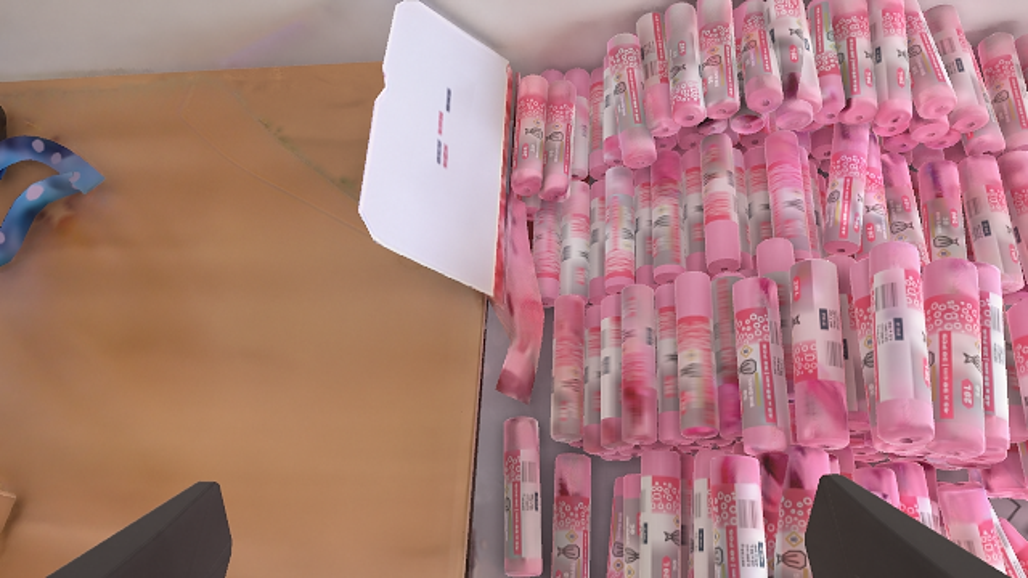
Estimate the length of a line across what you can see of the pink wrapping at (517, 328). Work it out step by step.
True span ≈ 14.9 cm
Endpoints: (509, 236), (524, 402)
Span in pixels = √((524 - 509)² + (402 - 236)²) = 167 px
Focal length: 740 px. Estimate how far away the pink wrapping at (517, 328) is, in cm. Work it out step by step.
Depth = focal length · true span / span in pixels = 740 · 14.9 / 167 = 66.0 cm
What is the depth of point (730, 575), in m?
0.431
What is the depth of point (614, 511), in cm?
57.0
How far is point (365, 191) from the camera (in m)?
0.557
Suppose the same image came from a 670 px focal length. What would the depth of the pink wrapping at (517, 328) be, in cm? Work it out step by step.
Depth = focal length · true span / span in pixels = 670 · 14.9 / 167 = 59.8 cm
